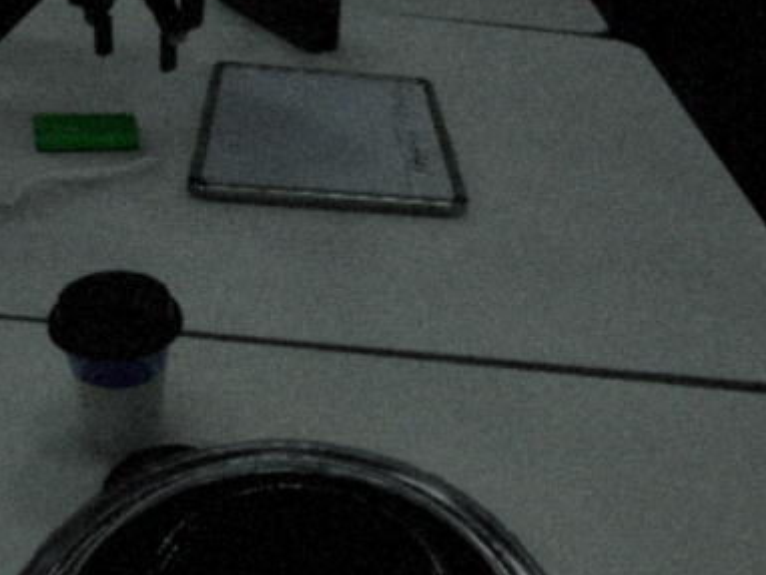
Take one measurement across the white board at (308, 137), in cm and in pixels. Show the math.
True span ≈ 28.2 cm
Endpoints: (198, 130), (453, 148)
Span in pixels = √((453 − 198)² + (148 − 130)²) = 256 px
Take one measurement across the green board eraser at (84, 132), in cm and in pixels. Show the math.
True span ≈ 10.2 cm
Endpoints: (34, 132), (137, 132)
Span in pixels = 137 − 34 = 103 px
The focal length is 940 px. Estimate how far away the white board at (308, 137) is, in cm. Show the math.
Distance from the camera = focal length × true span / span in pixels = 940 × 28.2 / 256 = 103.5 cm
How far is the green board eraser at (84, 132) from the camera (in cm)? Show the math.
Distance from the camera = focal length × true span / span in pixels = 940 × 10.2 / 103 = 93.1 cm
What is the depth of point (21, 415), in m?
0.647
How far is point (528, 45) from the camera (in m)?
1.450
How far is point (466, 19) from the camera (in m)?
1.517
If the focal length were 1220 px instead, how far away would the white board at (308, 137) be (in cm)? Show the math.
Distance from the camera = focal length × true span / span in pixels = 1220 × 28.2 / 256 = 134.4 cm
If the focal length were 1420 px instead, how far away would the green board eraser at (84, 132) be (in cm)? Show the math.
Distance from the camera = focal length × true span / span in pixels = 1420 × 10.2 / 103 = 140.6 cm
